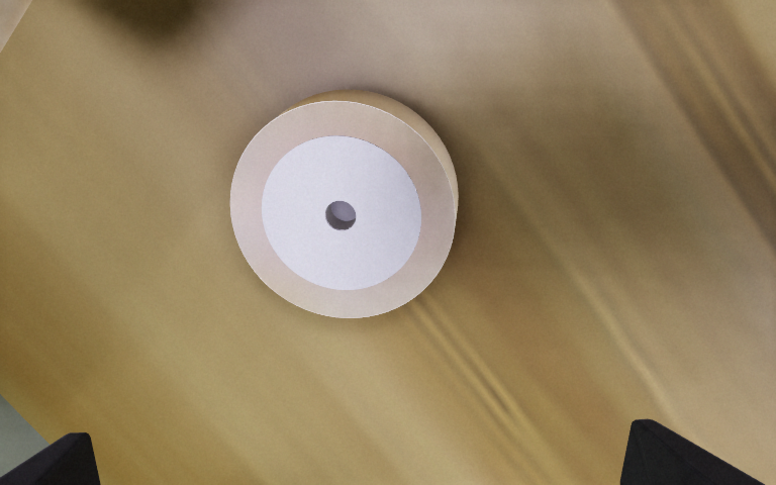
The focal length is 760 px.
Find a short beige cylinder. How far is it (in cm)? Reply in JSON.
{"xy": [374, 193], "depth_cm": 25.6}
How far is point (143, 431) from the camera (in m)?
0.333
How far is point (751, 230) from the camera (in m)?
0.269
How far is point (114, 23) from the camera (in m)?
0.272
